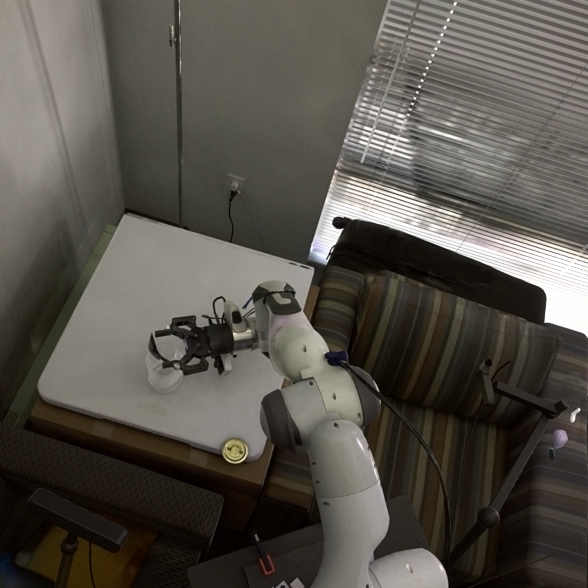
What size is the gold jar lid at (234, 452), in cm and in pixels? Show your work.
Actual span ~ 6.6 cm
Edges: (234, 438), (234, 464)
Span in the image = 464 - 438 = 26 px
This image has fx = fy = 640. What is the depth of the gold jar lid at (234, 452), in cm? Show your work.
Distance from the camera = focal length * actual span / span in the image = 640 * 6.6 / 26 = 162.5 cm
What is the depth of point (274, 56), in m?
1.803
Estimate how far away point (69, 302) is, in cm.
226.2
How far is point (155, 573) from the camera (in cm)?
165.2
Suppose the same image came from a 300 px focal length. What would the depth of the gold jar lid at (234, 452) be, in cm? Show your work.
Distance from the camera = focal length * actual span / span in the image = 300 * 6.6 / 26 = 76.2 cm
